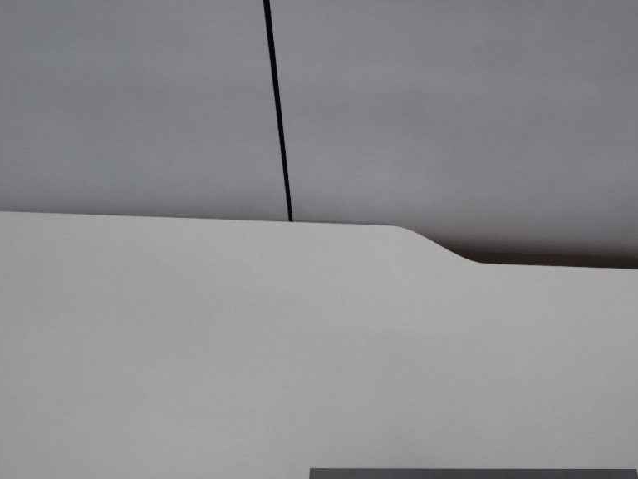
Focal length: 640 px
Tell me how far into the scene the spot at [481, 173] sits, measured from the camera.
That's 37.0 centimetres.
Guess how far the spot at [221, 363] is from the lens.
I'd say 37.7 centimetres.
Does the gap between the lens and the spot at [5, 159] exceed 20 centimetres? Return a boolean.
True
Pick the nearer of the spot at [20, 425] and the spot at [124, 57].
The spot at [124, 57], I think.
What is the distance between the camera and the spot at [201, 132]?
Depth: 35.3 centimetres.
